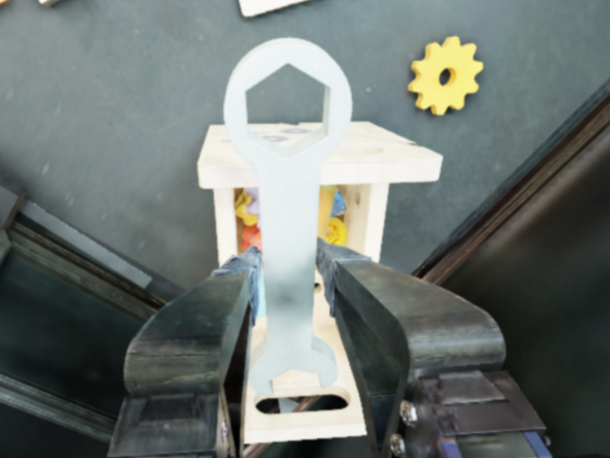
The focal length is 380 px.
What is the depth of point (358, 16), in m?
0.276
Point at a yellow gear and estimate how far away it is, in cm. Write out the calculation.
Position in the image: (443, 54)
Endpoints: (411, 68), (475, 82)
Size in the image = √((475 − 411)² + (82 − 68)²) = 66 px
True size ≈ 5.1 cm
Depth = focal length × true size / size in the image = 380 × 5.1 / 66 = 29.4 cm
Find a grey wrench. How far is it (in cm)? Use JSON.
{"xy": [290, 310], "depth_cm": 15.9}
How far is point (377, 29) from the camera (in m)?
0.280
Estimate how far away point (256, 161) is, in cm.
11.8
